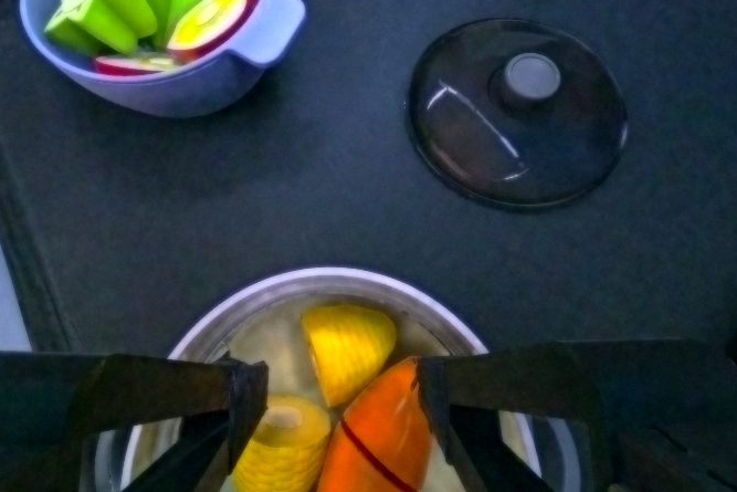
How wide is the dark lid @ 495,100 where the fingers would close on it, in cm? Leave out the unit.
11.7

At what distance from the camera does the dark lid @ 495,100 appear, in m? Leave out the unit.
0.177

